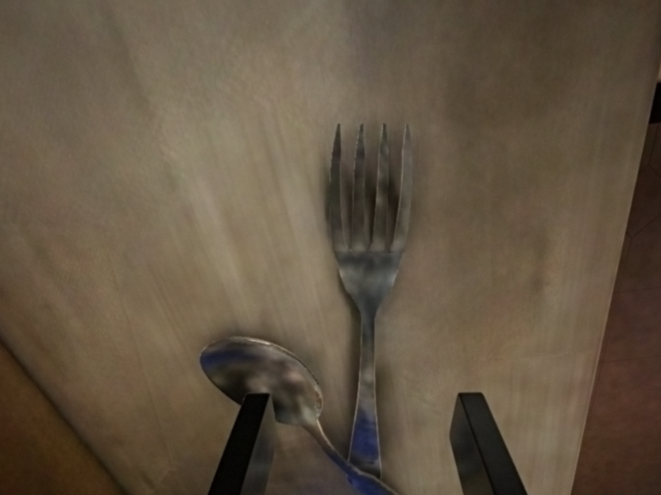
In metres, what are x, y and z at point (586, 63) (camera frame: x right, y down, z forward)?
(0.079, -0.057, 0.089)

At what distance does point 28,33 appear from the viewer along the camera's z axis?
101 millimetres

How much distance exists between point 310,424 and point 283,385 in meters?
0.024

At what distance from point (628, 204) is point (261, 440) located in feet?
0.478

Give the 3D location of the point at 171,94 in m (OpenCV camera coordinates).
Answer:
(-0.051, -0.049, 0.105)

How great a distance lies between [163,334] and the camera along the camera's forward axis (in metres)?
0.148

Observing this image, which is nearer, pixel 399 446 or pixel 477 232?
pixel 477 232

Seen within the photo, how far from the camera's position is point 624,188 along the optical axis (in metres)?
0.103

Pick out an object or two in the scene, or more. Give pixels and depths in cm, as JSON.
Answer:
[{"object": "metal spoon", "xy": [272, 366], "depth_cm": 14.9}, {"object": "metal fork", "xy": [361, 282], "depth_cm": 12.2}]

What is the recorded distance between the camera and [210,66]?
10.0 cm

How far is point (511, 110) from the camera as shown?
9.7 centimetres

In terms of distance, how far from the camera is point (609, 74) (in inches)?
3.53

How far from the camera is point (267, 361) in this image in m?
0.147

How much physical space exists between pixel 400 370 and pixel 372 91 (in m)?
0.121

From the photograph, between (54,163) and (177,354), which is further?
(177,354)

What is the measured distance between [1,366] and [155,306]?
79mm

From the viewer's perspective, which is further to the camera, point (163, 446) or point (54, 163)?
point (163, 446)

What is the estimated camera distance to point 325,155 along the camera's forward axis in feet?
0.354
